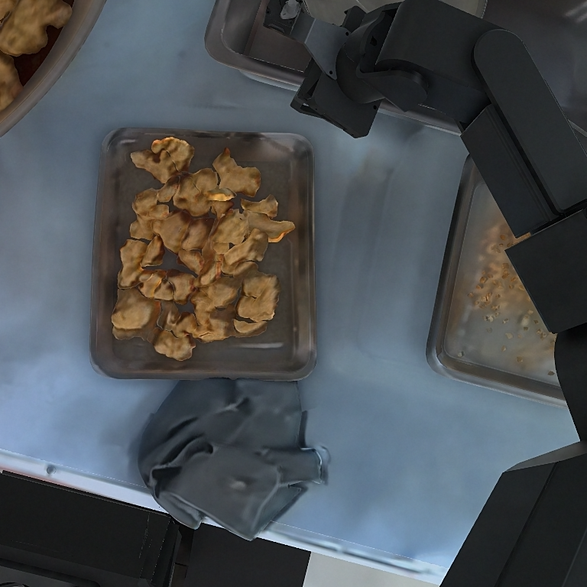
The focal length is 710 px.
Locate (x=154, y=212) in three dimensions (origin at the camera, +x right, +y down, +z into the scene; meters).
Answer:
(-0.153, -0.089, 0.779)

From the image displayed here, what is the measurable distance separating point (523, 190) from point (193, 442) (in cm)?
42.5

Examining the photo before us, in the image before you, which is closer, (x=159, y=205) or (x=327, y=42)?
(x=327, y=42)

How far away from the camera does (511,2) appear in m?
0.908

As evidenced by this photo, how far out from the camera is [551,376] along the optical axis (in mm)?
842

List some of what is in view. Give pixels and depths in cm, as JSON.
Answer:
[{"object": "dark grey cloth", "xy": [195, 461], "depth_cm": 74.8}]

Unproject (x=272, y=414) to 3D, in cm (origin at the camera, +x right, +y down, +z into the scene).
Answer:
(-2.4, 13.6, 79.2)

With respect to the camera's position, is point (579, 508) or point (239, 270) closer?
point (579, 508)

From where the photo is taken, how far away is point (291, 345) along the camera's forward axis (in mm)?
811

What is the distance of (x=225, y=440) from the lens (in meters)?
0.762

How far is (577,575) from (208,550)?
107.3 centimetres

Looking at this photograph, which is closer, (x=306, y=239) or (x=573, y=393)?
(x=573, y=393)

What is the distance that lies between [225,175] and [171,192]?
0.064 m

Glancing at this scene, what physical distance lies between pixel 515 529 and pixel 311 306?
1.413 ft

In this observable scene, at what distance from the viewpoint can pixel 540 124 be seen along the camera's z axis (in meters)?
0.532

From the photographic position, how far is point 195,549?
1.342 m

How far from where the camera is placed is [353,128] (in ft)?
2.111

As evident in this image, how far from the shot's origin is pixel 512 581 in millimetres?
373
